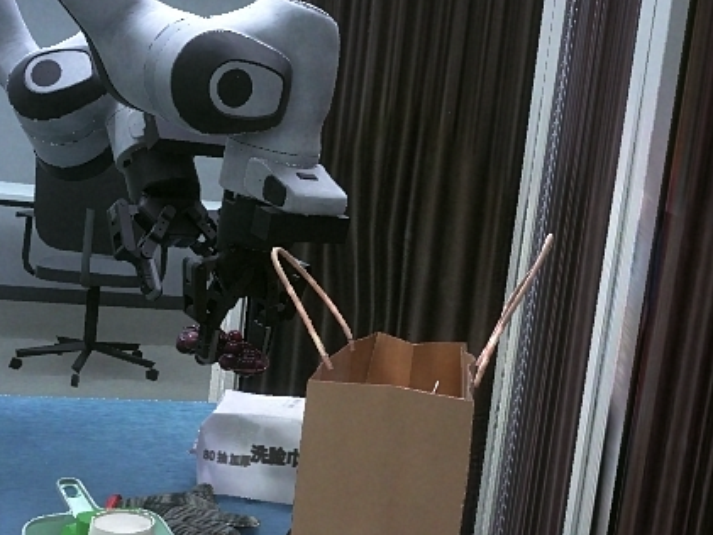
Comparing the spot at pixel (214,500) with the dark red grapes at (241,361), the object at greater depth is the spot at pixel (214,500).
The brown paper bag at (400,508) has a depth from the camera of 0.63 m.
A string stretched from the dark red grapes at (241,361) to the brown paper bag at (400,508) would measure 0.35 m.
